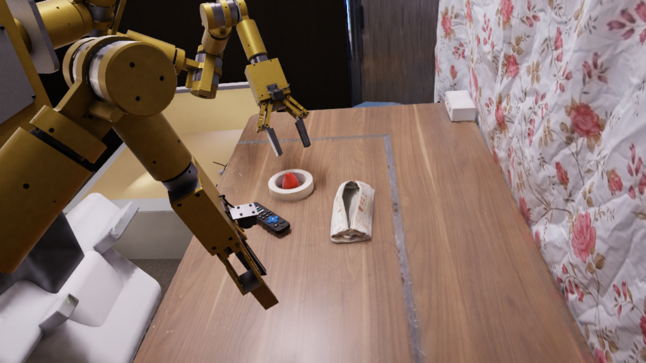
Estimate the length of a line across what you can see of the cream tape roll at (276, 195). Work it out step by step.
Physical span ~ 11.0 cm
Opposite edges: (269, 188), (312, 182)
Span in pixels = sqrt((312 - 269)**2 + (188 - 182)**2) = 43 px
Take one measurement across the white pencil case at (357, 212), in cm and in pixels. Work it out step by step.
Physical span ~ 9.2 cm
Opposite edges: (332, 211), (372, 214)
Span in pixels = sqrt((372 - 332)**2 + (214 - 211)**2) = 40 px
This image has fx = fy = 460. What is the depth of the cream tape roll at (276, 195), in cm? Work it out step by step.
Distance = focal length * physical span / span in pixels = 460 * 11.0 / 43 = 117.7 cm
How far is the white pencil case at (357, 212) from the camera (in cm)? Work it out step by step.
Distance = focal length * physical span / span in pixels = 460 * 9.2 / 40 = 105.8 cm
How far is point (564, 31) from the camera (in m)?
0.755
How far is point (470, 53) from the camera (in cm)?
120.4
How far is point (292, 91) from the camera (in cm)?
285.3
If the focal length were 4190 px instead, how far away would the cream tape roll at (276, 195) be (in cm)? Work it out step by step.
Distance = focal length * physical span / span in pixels = 4190 * 11.0 / 43 = 1071.9 cm
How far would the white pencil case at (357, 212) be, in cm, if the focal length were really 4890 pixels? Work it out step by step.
Distance = focal length * physical span / span in pixels = 4890 * 9.2 / 40 = 1124.7 cm
